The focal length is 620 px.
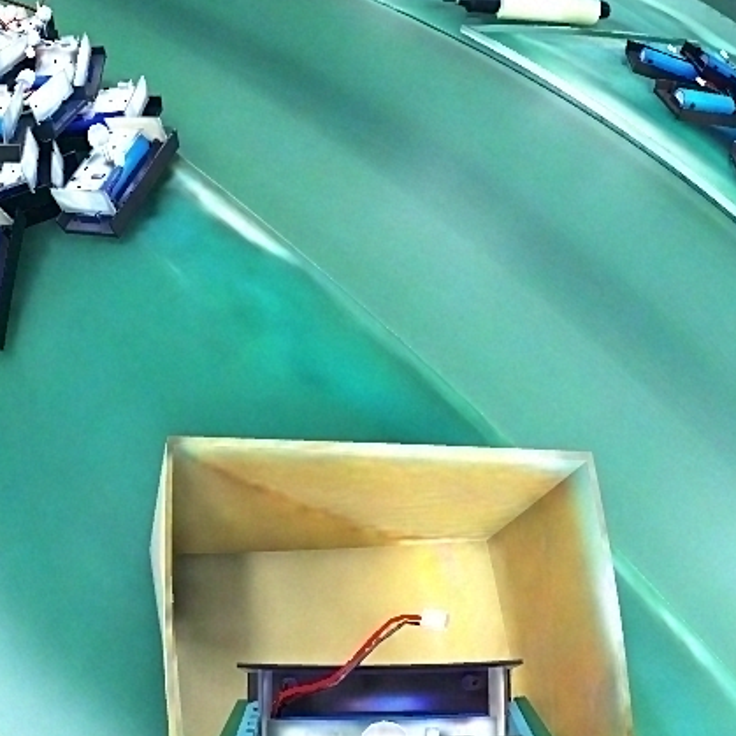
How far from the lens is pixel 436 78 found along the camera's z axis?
0.48 meters

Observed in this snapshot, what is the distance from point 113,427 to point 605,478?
25.9 centimetres

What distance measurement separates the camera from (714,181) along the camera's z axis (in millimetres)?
436

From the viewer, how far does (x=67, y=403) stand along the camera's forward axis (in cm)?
30.3

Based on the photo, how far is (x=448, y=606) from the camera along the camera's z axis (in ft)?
0.84

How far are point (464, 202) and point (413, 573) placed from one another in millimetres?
250

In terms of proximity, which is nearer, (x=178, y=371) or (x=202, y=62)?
(x=178, y=371)

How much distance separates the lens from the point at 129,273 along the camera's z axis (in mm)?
344

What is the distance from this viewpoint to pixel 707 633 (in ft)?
0.90

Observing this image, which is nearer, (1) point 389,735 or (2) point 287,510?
(1) point 389,735

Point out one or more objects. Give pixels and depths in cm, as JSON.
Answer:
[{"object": "electric screwdriver", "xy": [540, 2], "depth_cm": 52.0}]

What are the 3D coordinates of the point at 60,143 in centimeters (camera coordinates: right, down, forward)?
(-21.4, -16.6, 38.8)

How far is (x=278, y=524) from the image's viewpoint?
0.25 metres

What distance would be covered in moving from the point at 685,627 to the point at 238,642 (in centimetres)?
21.4

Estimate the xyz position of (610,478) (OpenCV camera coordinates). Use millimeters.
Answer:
(131, 57, 314)

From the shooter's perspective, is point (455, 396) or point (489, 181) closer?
point (455, 396)

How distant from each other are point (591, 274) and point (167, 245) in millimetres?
262

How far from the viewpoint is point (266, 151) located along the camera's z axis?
425mm
